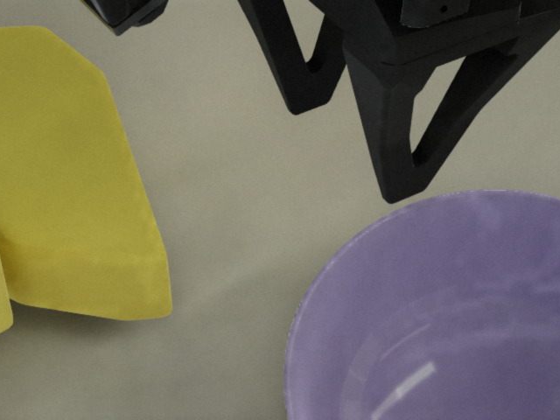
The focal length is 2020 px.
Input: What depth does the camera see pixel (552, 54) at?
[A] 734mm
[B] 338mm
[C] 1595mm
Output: [A] 734mm
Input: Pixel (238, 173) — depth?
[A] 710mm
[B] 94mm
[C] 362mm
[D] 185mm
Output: [A] 710mm
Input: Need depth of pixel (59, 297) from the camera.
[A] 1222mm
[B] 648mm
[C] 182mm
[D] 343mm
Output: [B] 648mm
